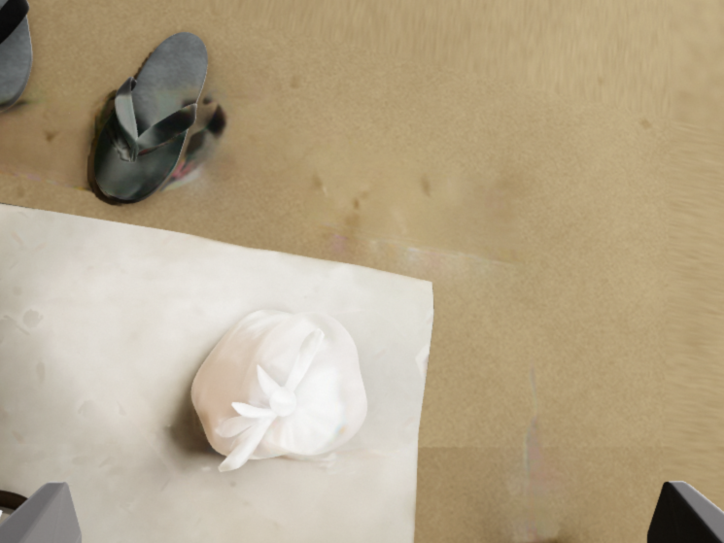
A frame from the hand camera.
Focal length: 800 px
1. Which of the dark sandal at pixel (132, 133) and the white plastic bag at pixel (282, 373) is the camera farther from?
The more distant is the dark sandal.
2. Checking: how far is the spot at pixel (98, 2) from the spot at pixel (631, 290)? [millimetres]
It comes to 894 millimetres.
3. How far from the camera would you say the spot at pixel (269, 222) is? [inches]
The spot at pixel (269, 222) sits about 44.2 inches away.
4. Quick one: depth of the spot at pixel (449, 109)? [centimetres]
About 123.2 centimetres.
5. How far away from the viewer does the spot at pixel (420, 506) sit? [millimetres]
The camera is 1079 millimetres from the spot at pixel (420, 506).
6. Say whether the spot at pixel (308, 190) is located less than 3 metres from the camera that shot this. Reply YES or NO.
YES.
